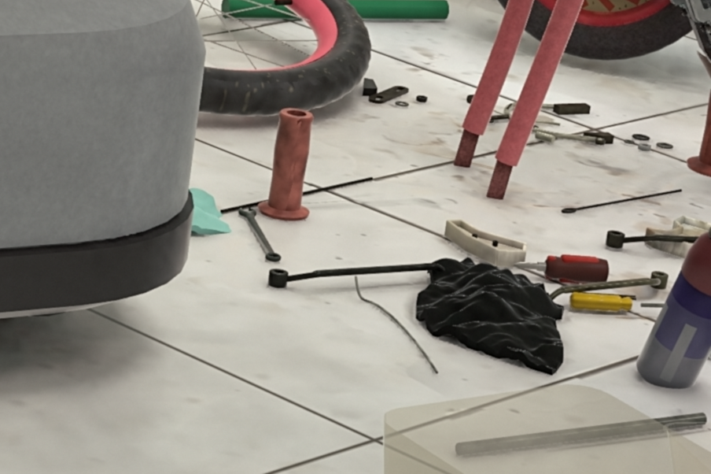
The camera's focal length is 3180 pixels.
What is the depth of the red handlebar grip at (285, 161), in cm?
258.4
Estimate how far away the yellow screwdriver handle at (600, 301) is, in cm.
248.4
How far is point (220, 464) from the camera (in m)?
2.099
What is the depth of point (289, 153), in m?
2.591
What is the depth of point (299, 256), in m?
2.522
